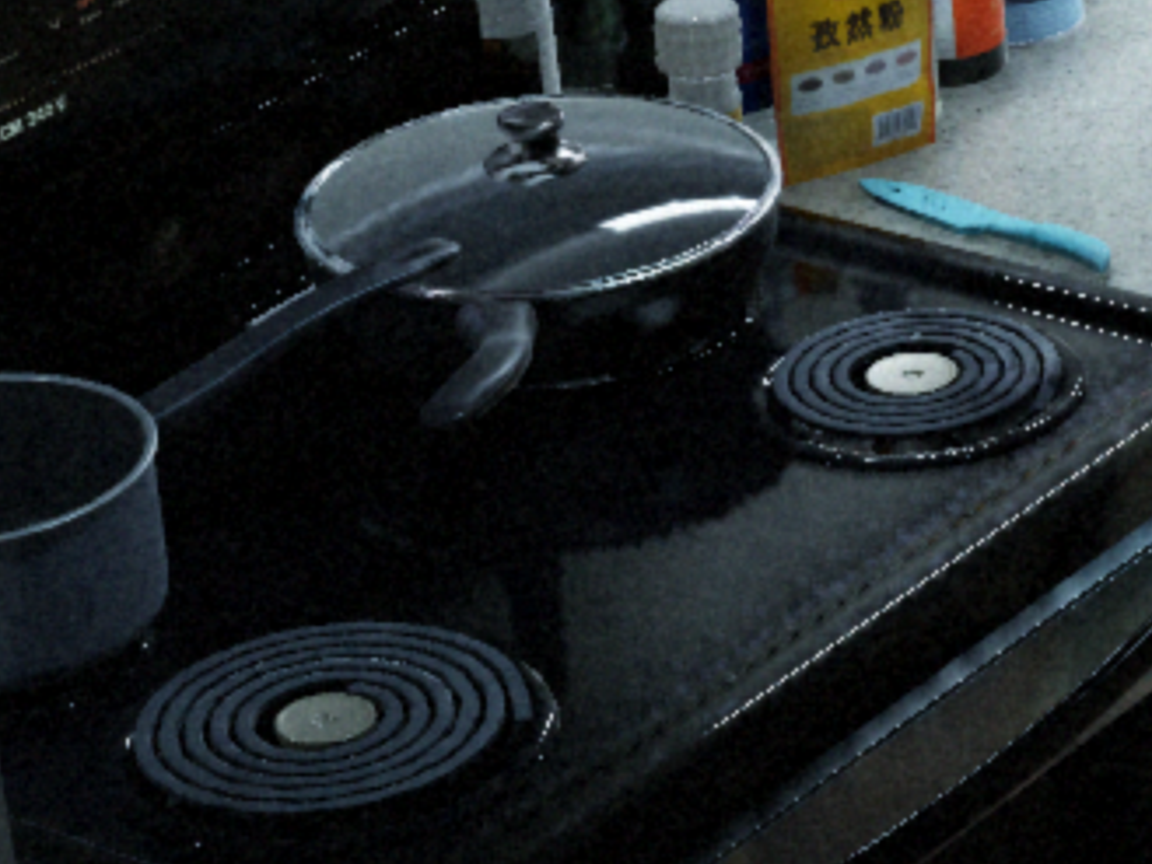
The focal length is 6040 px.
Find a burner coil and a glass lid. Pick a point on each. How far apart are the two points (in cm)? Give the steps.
Burner coil: pixel (337, 753), depth ≈ 290.4 cm
Glass lid: pixel (628, 187), depth ≈ 327.1 cm
Difference across the image ≈ 32.1 cm
Depth difference = 327.1 − 290.4 = 36.7 cm
Distance = √(difference across the image² + depth difference²) = √(32.1² + 36.7²) = 48.8 cm
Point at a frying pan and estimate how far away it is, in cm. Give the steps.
Location: (653, 323)
Edges: (402, 367), (755, 285)
Span in the image = √((755 − 402)² + (367 − 285)²) = 362 px
True span ≈ 19.6 cm
Distance from the camera = focal length × true span ÷ span in the image = 6040 × 19.6 ÷ 362 = 327.0 cm
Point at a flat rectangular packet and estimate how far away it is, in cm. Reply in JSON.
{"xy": [870, 26], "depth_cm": 359.1}
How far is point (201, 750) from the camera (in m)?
2.916
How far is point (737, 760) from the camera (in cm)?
291.1
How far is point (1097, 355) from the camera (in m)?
3.265
